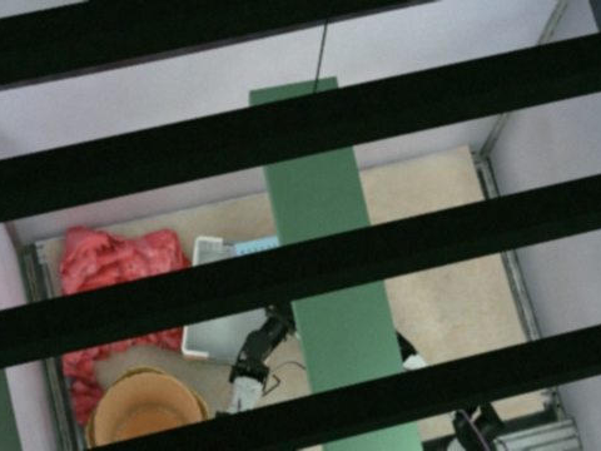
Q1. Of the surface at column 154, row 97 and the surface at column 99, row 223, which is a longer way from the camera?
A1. surface at column 99, row 223

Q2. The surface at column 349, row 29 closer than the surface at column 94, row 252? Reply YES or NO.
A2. YES

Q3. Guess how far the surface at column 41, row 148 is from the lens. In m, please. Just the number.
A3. 3.22

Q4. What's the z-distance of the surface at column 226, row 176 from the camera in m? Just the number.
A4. 3.67

